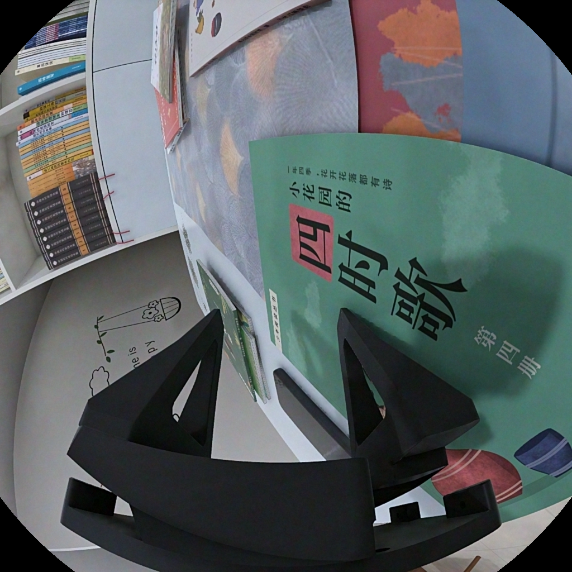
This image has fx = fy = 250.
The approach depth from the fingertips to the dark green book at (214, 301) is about 8.5 inches.
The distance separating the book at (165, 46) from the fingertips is 15.3 inches.
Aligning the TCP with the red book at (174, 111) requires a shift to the left.
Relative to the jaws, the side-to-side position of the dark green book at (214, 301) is 4.4 inches to the left.
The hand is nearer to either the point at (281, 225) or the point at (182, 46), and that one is the point at (281, 225).
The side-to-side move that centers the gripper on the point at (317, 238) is 0.7 inches to the right.
